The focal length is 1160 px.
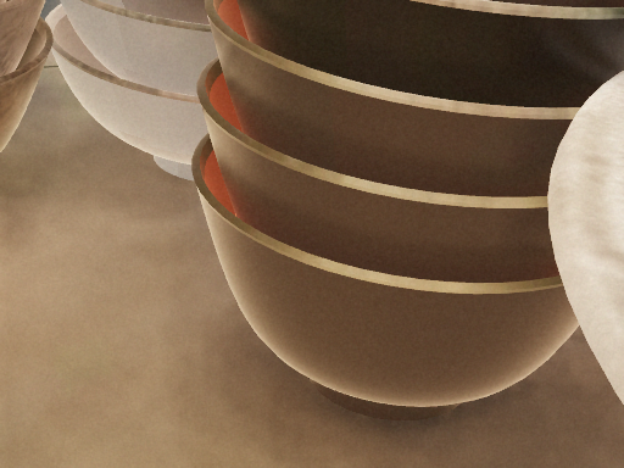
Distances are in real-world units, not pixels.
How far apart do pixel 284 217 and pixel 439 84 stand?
52 mm

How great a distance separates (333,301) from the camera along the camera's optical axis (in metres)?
0.277

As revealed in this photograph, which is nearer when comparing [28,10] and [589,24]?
[589,24]

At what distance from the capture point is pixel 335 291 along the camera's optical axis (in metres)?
0.274

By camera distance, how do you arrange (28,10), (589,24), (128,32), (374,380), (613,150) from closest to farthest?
(613,150)
(589,24)
(374,380)
(28,10)
(128,32)

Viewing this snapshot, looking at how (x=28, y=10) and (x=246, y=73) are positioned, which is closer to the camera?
(x=246, y=73)

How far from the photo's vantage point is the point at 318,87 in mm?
255

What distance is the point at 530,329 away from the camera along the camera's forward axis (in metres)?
0.284

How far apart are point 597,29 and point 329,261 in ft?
0.260

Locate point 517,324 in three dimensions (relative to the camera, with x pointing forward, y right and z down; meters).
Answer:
(0.280, 0.050, 0.022)

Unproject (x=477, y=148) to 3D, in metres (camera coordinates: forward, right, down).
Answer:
(0.253, 0.036, -0.019)

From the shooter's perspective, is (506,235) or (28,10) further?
(28,10)

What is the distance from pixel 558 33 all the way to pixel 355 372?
10.1 cm

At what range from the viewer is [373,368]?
29.0 cm

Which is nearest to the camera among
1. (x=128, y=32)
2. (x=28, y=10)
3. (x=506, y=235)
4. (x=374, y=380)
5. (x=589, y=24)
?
(x=589, y=24)

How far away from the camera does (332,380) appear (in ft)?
0.993

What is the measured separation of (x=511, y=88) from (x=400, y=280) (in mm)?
50

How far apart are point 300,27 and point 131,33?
155mm

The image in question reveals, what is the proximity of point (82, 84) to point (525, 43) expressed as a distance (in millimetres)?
217

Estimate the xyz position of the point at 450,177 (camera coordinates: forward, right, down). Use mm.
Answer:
(260, 31, -13)

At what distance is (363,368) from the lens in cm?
29.1

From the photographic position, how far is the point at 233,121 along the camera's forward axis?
1.070 feet

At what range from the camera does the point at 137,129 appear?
1.368 ft
